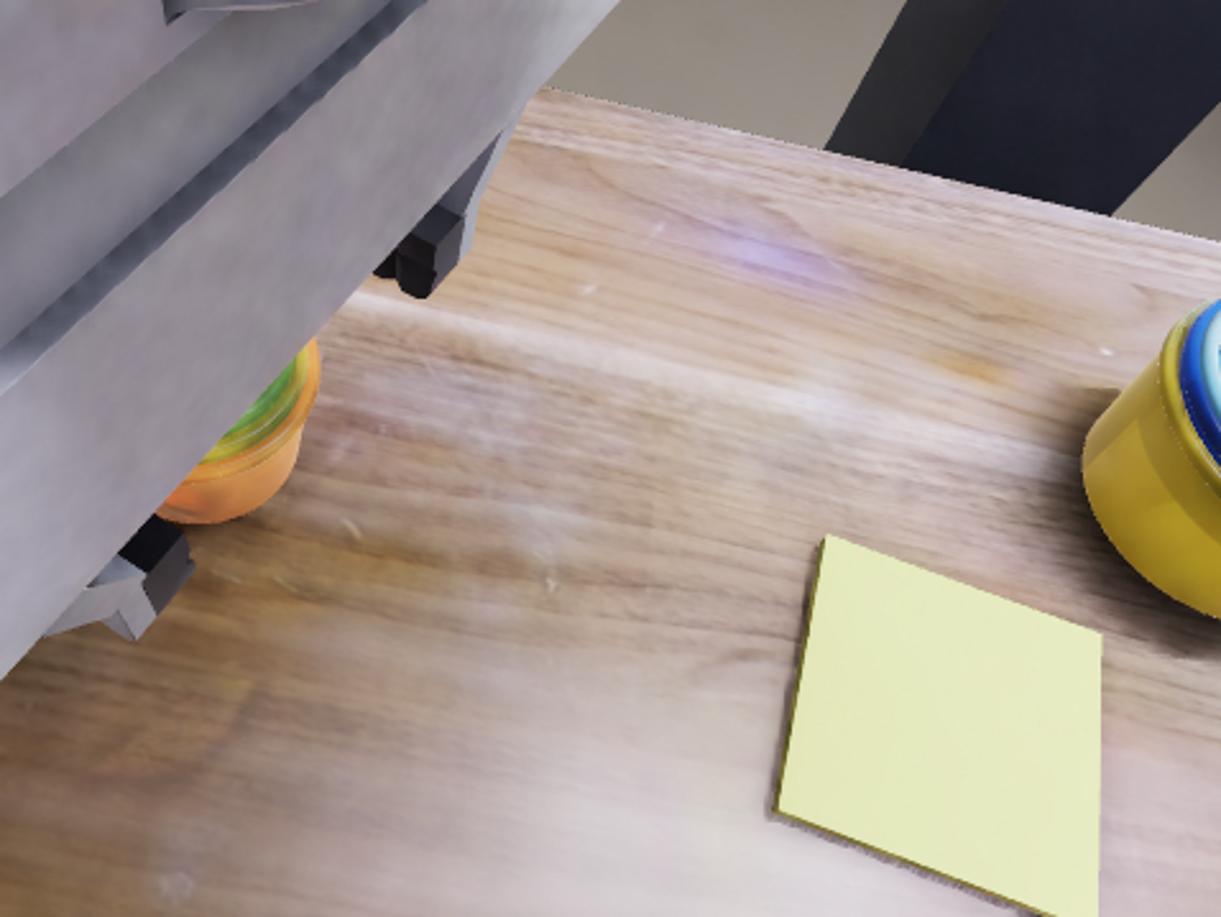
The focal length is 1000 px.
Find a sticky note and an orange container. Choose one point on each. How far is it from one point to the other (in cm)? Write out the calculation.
Sticky note: pixel (1007, 721), depth ≈ 25.1 cm
Orange container: pixel (266, 471), depth ≈ 24.0 cm
Difference across the image ≈ 19.5 cm
Depth difference = 25.1 - 24.0 = 1.1 cm
Straight-line distance = √(difference across the image² + depth difference²) = √(19.5² + 1.1²) = 19.5 cm
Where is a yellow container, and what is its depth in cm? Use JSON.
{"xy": [1176, 481], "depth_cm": 25.6}
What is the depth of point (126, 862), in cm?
21.6
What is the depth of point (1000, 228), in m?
0.347
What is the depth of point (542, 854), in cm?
22.7
